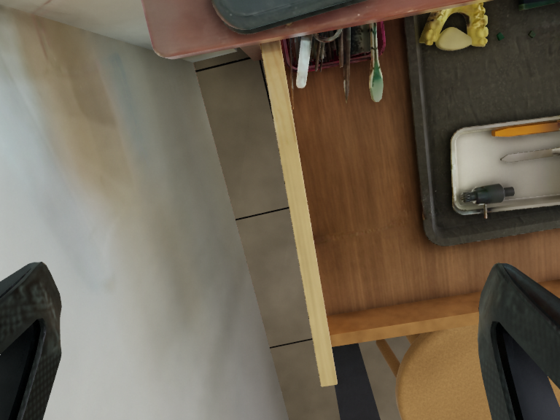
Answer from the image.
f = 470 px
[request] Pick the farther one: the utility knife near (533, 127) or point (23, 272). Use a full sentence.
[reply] Of the utility knife near (533, 127) and point (23, 272), the one sitting further away is the utility knife near (533, 127).
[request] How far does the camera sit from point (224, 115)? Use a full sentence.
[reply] Point (224, 115) lies at roughly 1222 mm from the camera.
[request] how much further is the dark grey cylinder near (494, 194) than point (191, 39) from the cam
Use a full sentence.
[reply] The depth of the dark grey cylinder near (494, 194) exceeds that of point (191, 39) by 168 mm.
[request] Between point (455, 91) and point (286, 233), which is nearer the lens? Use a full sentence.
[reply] Out of point (286, 233) and point (455, 91), closest to the camera is point (455, 91).
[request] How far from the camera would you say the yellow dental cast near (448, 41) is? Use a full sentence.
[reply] The camera is separated from the yellow dental cast near (448, 41) by 471 mm.
